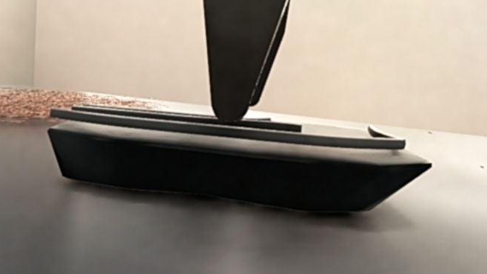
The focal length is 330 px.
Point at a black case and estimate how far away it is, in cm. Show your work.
Position in the image: (360, 158)
Edge pixels: (52, 145), (420, 175)
Size in pixels = sqrt((420 - 52)**2 + (175 - 145)**2) = 369 px
True size ~ 10.7 cm
Distance = focal length * true size / size in pixels = 330 * 10.7 / 369 = 9.6 cm
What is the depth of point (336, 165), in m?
0.086
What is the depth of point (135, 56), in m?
1.812
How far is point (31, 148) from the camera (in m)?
0.154
